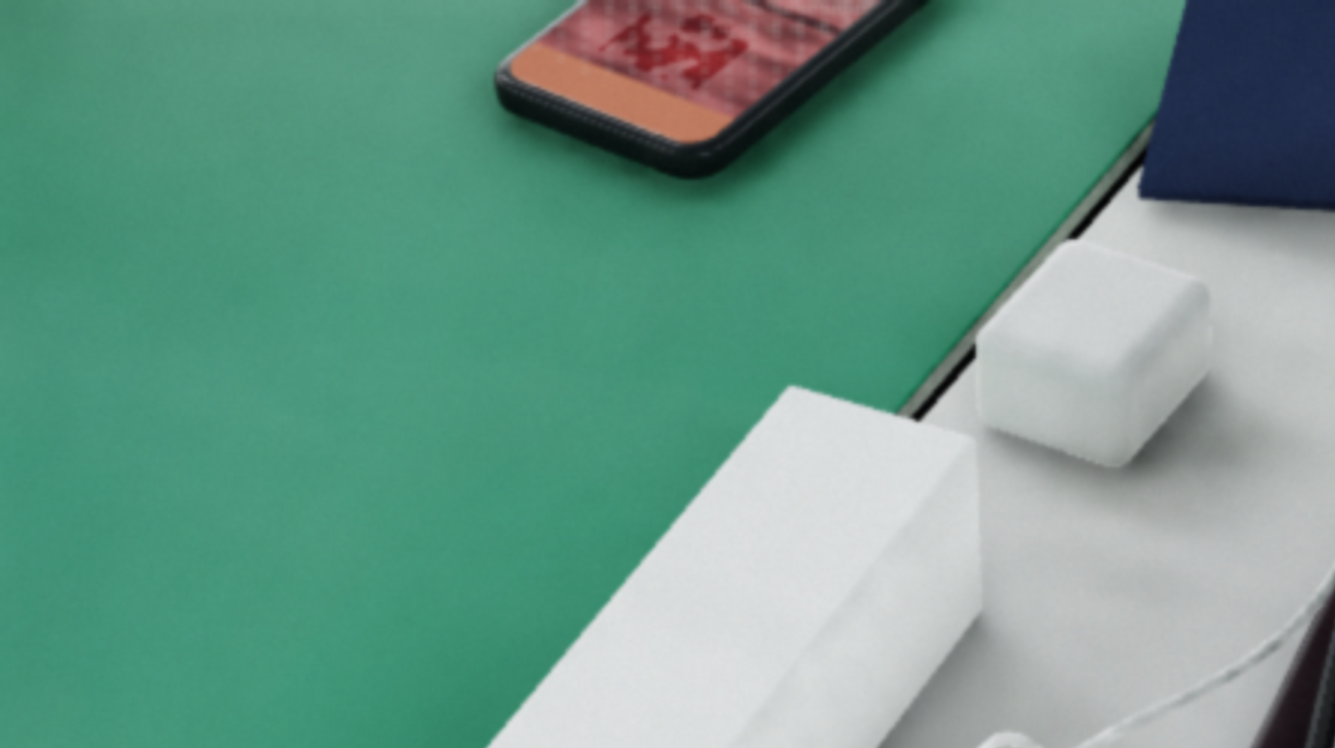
how wide the charger is? Reply in plain English. About 5 cm across.
